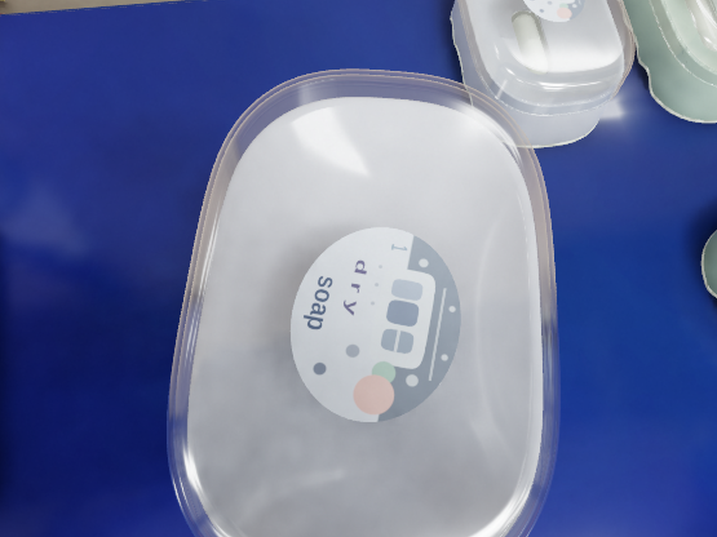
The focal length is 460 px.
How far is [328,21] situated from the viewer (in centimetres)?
32.9

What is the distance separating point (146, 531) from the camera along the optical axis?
22.8cm

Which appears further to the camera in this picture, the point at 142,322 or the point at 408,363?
the point at 142,322

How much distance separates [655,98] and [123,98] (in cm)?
35.0

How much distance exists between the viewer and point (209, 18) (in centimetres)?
33.2

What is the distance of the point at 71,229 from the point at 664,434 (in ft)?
1.16

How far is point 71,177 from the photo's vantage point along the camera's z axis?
29.5 cm

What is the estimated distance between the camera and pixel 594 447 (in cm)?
23.1

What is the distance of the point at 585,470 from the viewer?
22.7cm

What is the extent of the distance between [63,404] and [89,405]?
0.043 ft

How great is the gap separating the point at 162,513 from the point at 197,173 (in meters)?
0.19

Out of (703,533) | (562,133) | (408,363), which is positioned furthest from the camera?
(562,133)

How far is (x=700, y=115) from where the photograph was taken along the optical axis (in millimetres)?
288

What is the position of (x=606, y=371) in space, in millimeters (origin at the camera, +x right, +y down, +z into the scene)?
(139, 57, 243)

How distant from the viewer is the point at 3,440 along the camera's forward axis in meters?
0.25

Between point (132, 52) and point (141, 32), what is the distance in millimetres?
17

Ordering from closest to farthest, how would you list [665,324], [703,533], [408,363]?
[408,363] < [703,533] < [665,324]

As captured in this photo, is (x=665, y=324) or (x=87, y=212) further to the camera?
(x=87, y=212)

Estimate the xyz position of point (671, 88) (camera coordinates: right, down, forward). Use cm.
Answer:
(20.3, -11.6, 28.6)

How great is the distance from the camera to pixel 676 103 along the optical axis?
0.950 ft

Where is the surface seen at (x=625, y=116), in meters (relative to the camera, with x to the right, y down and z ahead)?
(0.179, -0.101, 0.297)

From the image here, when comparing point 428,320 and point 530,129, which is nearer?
point 428,320

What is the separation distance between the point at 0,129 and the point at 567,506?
1.298ft
